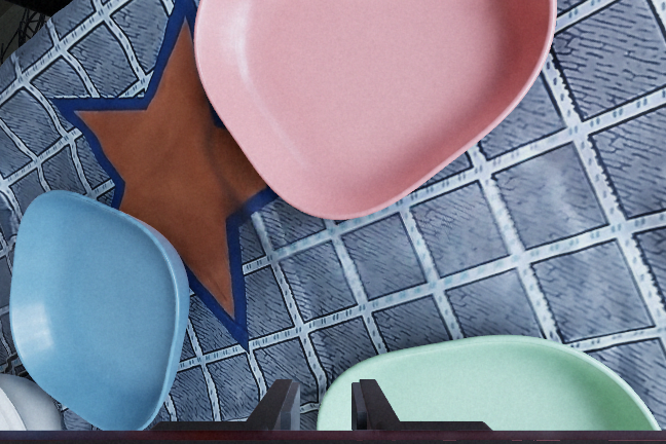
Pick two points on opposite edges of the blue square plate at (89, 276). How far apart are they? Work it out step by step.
True span ≈ 14.1 cm
Edges: (75, 413), (116, 209)
Span in the image = sqrt((116 - 75)^2 + (413 - 209)^2) = 208 px
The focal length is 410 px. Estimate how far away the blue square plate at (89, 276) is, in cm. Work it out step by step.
Distance from the camera = focal length * true span / span in the image = 410 * 14.1 / 208 = 27.8 cm
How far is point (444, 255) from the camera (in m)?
0.199
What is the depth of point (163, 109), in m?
0.252
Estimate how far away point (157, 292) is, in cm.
26.7
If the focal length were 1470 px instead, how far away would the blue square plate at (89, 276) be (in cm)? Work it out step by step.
Distance from the camera = focal length * true span / span in the image = 1470 * 14.1 / 208 = 99.6 cm
